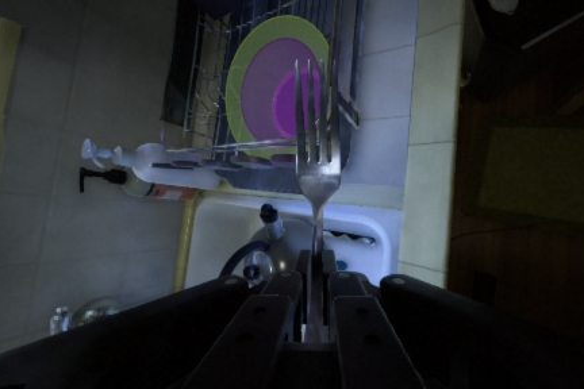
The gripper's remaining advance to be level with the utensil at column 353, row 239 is 35.2 cm.
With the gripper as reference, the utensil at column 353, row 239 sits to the right.
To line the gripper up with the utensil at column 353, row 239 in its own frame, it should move 7.7 cm right and 7.0 cm down.
